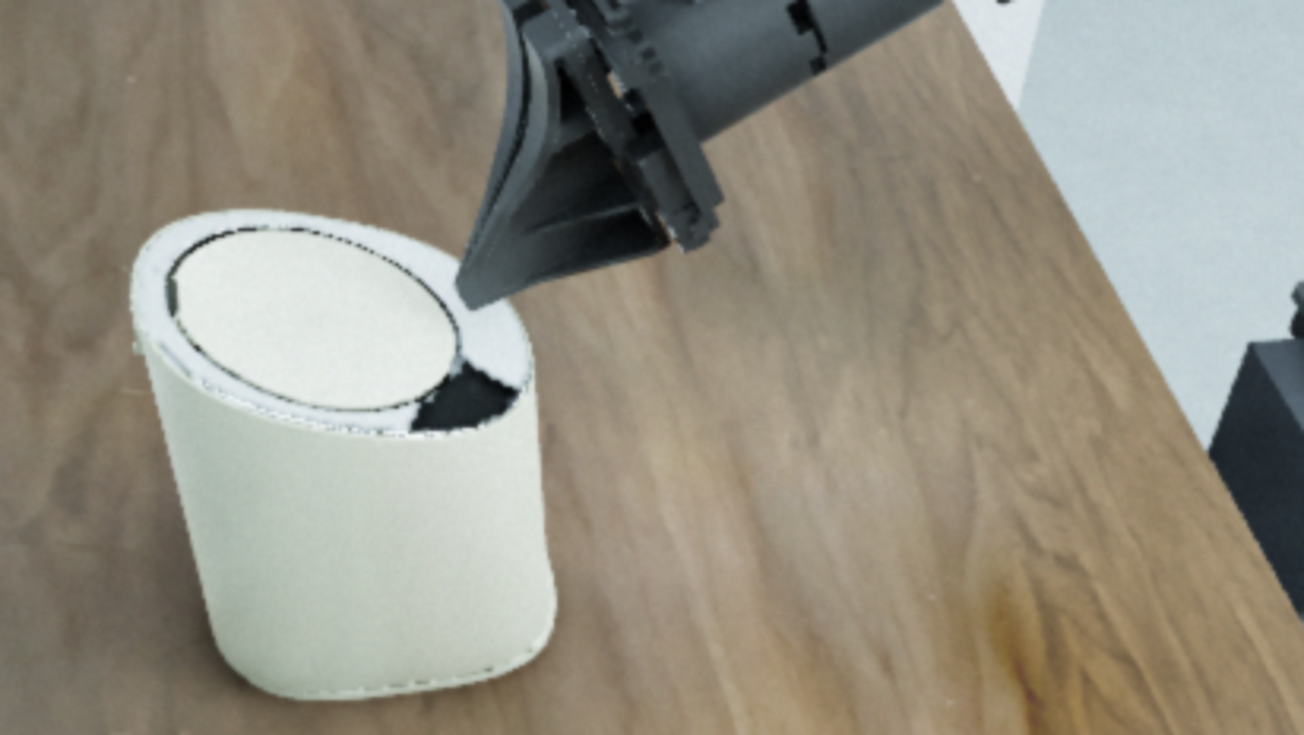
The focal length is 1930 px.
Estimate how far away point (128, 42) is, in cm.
104.8
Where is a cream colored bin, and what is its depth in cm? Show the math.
Location: (314, 312)
Endpoints: (323, 218), (359, 690)
Size in the image = sqrt((359 - 323)^2 + (690 - 218)^2) = 473 px
Physical size ≈ 18.2 cm
Distance = focal length * physical size / size in the image = 1930 * 18.2 / 473 = 74.3 cm
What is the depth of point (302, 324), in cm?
69.9
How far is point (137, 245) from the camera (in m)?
0.93
